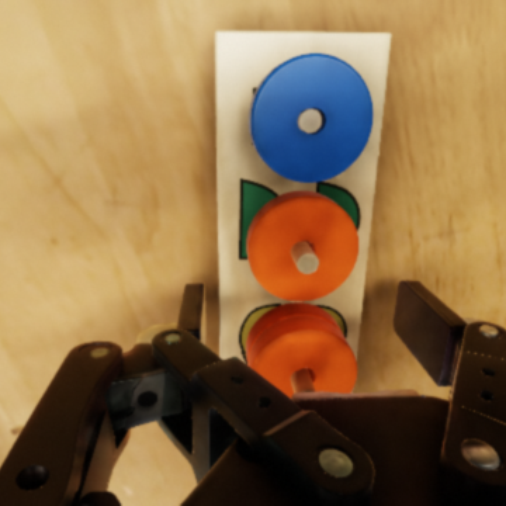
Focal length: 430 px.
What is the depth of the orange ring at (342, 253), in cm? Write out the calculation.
Actual span ~ 3.6 cm
Edge pixels: (261, 286), (341, 206)
Span in pixels = sqrt((341 - 261)**2 + (286 - 206)**2) = 113 px
Distance = focal length * actual span / span in pixels = 430 * 3.6 / 113 = 13.7 cm
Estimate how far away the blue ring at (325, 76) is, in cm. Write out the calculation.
Actual span ~ 3.6 cm
Edge pixels: (311, 53), (311, 182)
Span in pixels = 182 - 53 = 129 px
Distance = focal length * actual span / span in pixels = 430 * 3.6 / 129 = 12.0 cm
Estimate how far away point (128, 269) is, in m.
0.161
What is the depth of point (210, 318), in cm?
17.1
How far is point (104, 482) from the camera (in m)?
0.094
